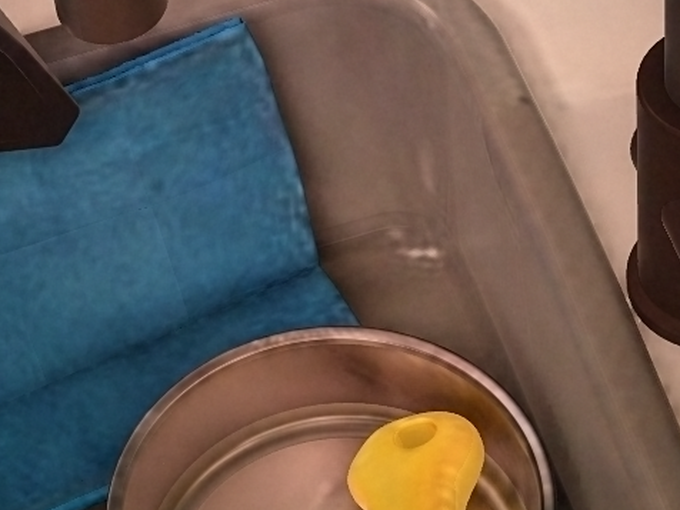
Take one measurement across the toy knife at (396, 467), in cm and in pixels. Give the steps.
Real size ≈ 3.0 cm
Endpoints: (350, 467), (482, 467)
Size in pixels = 482 - 350 = 132 px
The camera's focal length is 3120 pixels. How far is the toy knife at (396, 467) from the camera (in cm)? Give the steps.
Depth = focal length · real size / size in pixels = 3120 · 3.0 / 132 = 70.9 cm
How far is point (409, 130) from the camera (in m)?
0.74
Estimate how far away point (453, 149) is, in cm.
73.1
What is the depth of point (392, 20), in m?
0.72
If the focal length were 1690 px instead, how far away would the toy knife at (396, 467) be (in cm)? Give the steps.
Depth = focal length · real size / size in pixels = 1690 · 3.0 / 132 = 38.4 cm
